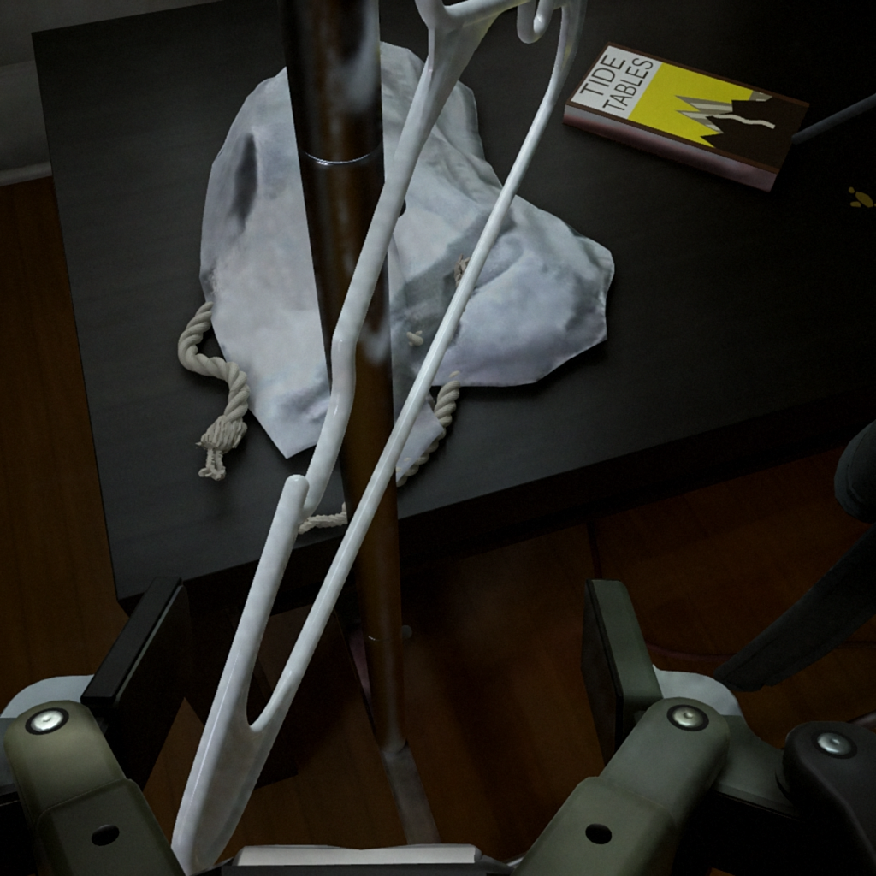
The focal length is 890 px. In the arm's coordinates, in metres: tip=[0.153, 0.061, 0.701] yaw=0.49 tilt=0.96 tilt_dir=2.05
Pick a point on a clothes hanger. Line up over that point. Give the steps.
Clothes hanger: pixel (220, 768)
Going straight down, the gripper lands: below the picture
Offset right in the picture ≈ -0.045 m
Offset up in the picture ≈ -0.019 m, ignoring height (the point only appears above the landing spot because of the viewpoint)
Picture right, in the arm's axes = (cos(yaw), sin(yaw)) = (cos(0.49), sin(0.49)) = (0.882, 0.471)
Picture up, in the arm's axes = (-sin(yaw), cos(yaw)) = (-0.471, 0.882)
Move = offset right × picture right + offset up × picture up = -0.045 × (0.882, 0.471) + (-0.019) × (-0.471, 0.882) = (-0.031, -0.038) m
Goal = tip + move = (0.153, 0.061) + (-0.031, -0.038) = (0.122, 0.023) m
Distance to move = √((-0.031)² + (-0.038)²) = 0.049 m
Lined up to begin with (within 0.02 m)? 0.049 ≥ 0.02, so no
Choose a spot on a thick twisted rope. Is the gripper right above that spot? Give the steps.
Thick twisted rope: pixel (221, 435)
Going straight down, the gripper lands: below the picture
Offset right in the picture ≈ -0.113 m
Offset up in the picture ≈ 0.215 m
Picture right, in the arm's axes = (cos(yaw), sin(yaw)) = (cos(0.49), sin(0.49)) = (0.882, 0.471)
Picture up, in the arm's axes = (-sin(yaw), cos(yaw)) = (-0.471, 0.882)
Move = offset right × picture right + offset up × picture up = -0.113 × (0.882, 0.471) + 0.215 × (-0.471, 0.882) = (-0.201, 0.136) m
Goal = tip + move = (0.153, 0.061) + (-0.201, 0.136) = (-0.048, 0.197) m
Distance to move = √((-0.201)² + 0.136²) = 0.243 m
Lined up (within 0.02 m)? 0.243 ≥ 0.02, so no
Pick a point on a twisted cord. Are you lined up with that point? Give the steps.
Twisted cord: pixel (442, 415)
Going straight down, the gripper lands: below the picture
Offset right in the picture ≈ 0.017 m
Offset up in the picture ≈ 0.237 m
Picture right, in the arm's axes = (cos(yaw), sin(yaw)) = (cos(0.49), sin(0.49)) = (0.882, 0.471)
Picture up, in the arm's axes = (-sin(yaw), cos(yaw)) = (-0.471, 0.882)
Move = offset right × picture right + offset up × picture up = 0.017 × (0.882, 0.471) + 0.237 × (-0.471, 0.882) = (-0.097, 0.217) m
Goal = tip + move = (0.153, 0.061) + (-0.097, 0.217) = (0.056, 0.278) m
Distance to move = √((-0.097)² + 0.217²) = 0.238 m
Lined up (within 0.02 m)? 0.238 ≥ 0.02, so no
